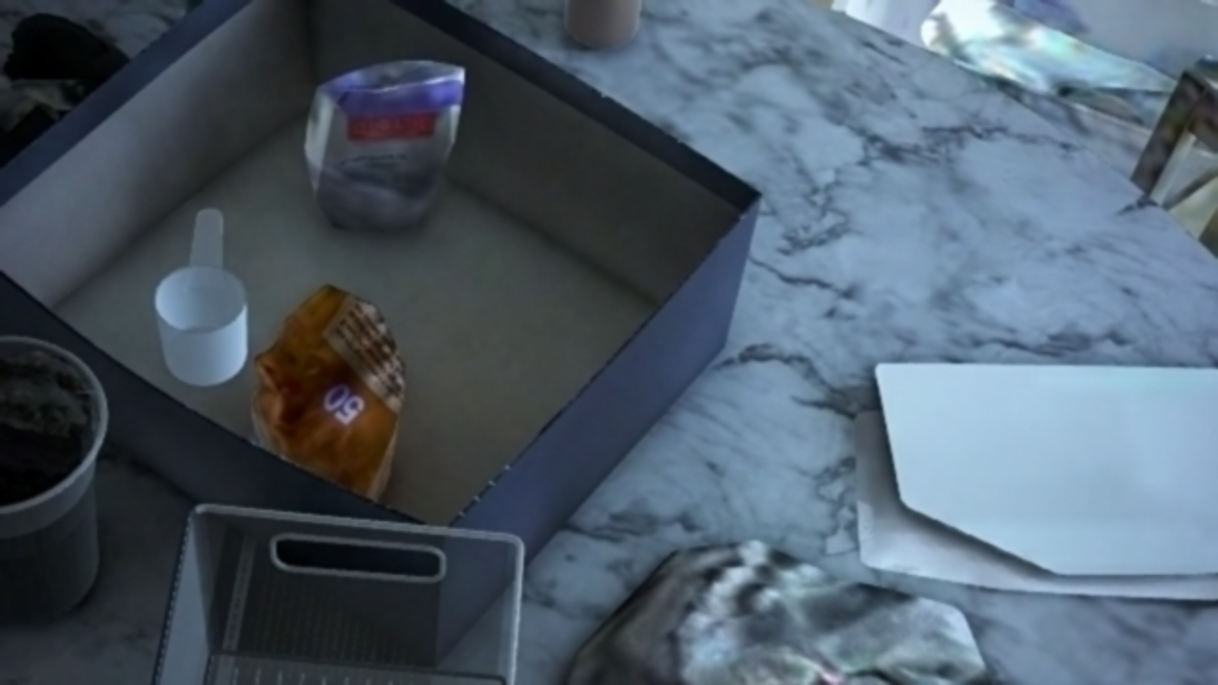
How far should the jaws open to grab the purple pouch near (360, 160)? I need it in cm. Use a full sentence.
The purple pouch near (360, 160) is approximately 7.9 cm in width.

